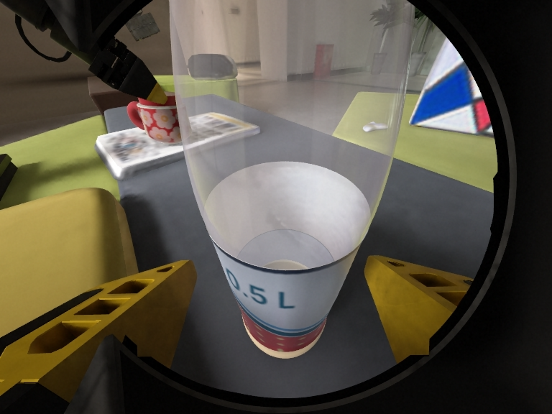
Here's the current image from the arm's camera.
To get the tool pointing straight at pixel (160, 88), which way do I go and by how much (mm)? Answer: left 204 mm and up 105 mm
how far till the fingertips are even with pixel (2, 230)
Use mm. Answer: 78 mm
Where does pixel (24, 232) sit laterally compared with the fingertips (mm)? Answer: left 251 mm
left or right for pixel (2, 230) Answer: left
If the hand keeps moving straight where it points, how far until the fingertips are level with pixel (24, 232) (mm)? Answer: 75 mm
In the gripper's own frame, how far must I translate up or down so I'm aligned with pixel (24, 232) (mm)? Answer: down 33 mm
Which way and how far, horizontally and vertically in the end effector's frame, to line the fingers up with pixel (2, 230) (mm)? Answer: left 278 mm and down 33 mm
